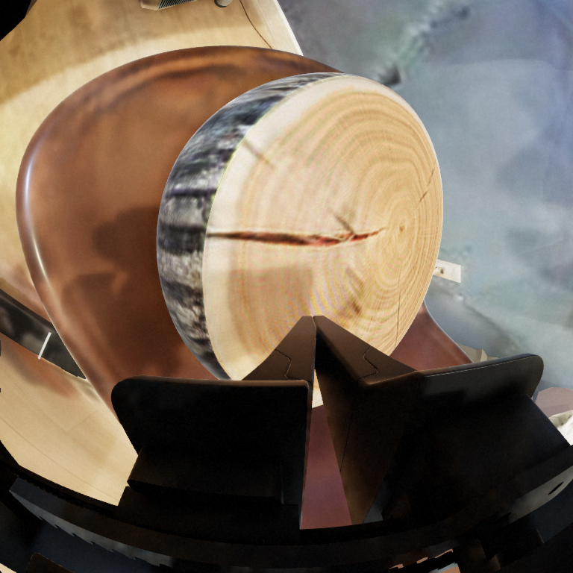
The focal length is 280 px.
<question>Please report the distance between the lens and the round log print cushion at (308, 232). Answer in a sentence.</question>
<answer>The camera is 201mm from the round log print cushion at (308, 232).</answer>
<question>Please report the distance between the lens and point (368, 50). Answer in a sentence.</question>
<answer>The camera is 502mm from point (368, 50).</answer>
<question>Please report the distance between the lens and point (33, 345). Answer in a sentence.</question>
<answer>The camera is 423mm from point (33, 345).</answer>
